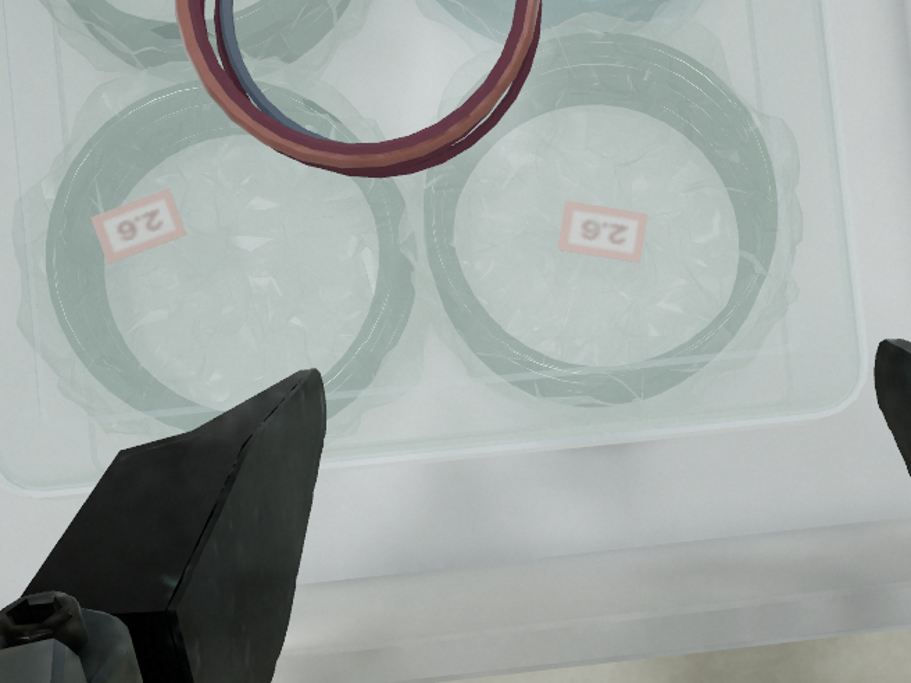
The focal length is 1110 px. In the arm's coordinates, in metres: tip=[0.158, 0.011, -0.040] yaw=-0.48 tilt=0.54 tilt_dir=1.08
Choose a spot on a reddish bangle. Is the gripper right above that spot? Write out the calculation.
Reddish bangle: pixel (184, 22)
Spot straight below the gripper: (584, 407)
Offset right in the picture ≈ -0.059 m
Offset up in the picture ≈ 0.061 m
Picture right, in the arm's axes = (cos(yaw), sin(yaw)) = (cos(-0.48), sin(-0.48)) = (0.887, -0.462)
Picture up, in the arm's axes = (-sin(yaw), cos(yaw)) = (0.462, 0.887)
Move = offset right × picture right + offset up × picture up = -0.059 × (0.887, -0.462) + 0.061 × (0.462, 0.887) = (-0.024, 0.081) m
Target = tip + move = (0.158, 0.011) + (-0.024, 0.081) = (0.134, 0.092) m
Length of the move = √((-0.024)² + 0.081²) = 0.084 m
Lined up (within 0.02 m)? 0.084 ≥ 0.02, so no
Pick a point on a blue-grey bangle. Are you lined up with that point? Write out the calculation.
Blue-grey bangle: pixel (236, 56)
Spot straight below the gripper: (584, 407)
Offset right in the picture ≈ -0.053 m
Offset up in the picture ≈ 0.058 m
Picture right, in the arm's axes = (cos(yaw), sin(yaw)) = (cos(-0.48), sin(-0.48)) = (0.887, -0.462)
Picture up, in the arm's axes = (-sin(yaw), cos(yaw)) = (0.462, 0.887)
Move = offset right × picture right + offset up × picture up = -0.053 × (0.887, -0.462) + 0.058 × (0.462, 0.887) = (-0.020, 0.076) m
Target = tip + move = (0.158, 0.011) + (-0.020, 0.076) = (0.138, 0.087) m
Length of the move = √((-0.020)² + 0.076²) = 0.079 m
Lined up (within 0.02 m)? 0.079 ≥ 0.02, so no
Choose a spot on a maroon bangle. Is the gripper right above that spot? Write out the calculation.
Maroon bangle: pixel (414, 140)
Spot straight below the gripper: (584, 407)
Offset right in the picture ≈ -0.024 m
Offset up in the picture ≈ 0.040 m
Picture right, in the arm's axes = (cos(yaw), sin(yaw)) = (cos(-0.48), sin(-0.48)) = (0.887, -0.462)
Picture up, in the arm's axes = (-sin(yaw), cos(yaw)) = (0.462, 0.887)
Move = offset right × picture right + offset up × picture up = -0.024 × (0.887, -0.462) + 0.040 × (0.462, 0.887) = (-0.003, 0.047) m
Target = tip + move = (0.158, 0.011) + (-0.003, 0.047) = (0.155, 0.058) m
Length of the move = √((-0.003)² + 0.047²) = 0.047 m
Lined up (within 0.02 m)? 0.047 ≥ 0.02, so no
